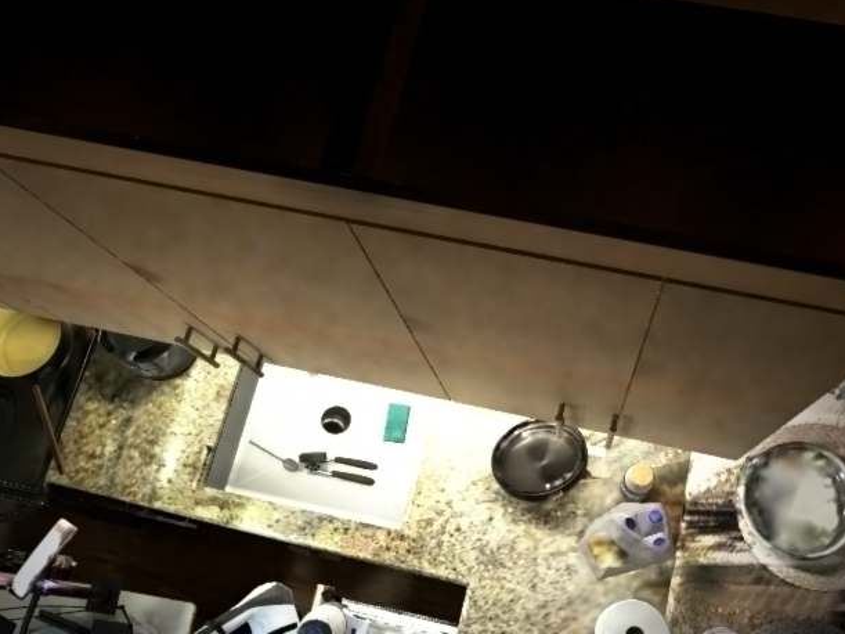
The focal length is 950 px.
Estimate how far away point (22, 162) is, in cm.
99.0
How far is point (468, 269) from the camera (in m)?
1.007
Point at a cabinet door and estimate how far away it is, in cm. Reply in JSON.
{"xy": [511, 306], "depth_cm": 110.8}
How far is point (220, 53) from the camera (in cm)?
101.3
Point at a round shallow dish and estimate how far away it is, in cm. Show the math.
Position in the image: (816, 510)
Endpoints: (757, 456), (844, 544)
Size in pixels = sqrt((844 - 757)**2 + (544 - 456)**2) = 124 px
Actual size ~ 26.6 cm
Depth = focal length * actual size / size in pixels = 950 * 26.6 / 124 = 203.8 cm
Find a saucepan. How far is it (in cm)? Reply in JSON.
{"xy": [10, 335], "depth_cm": 252.9}
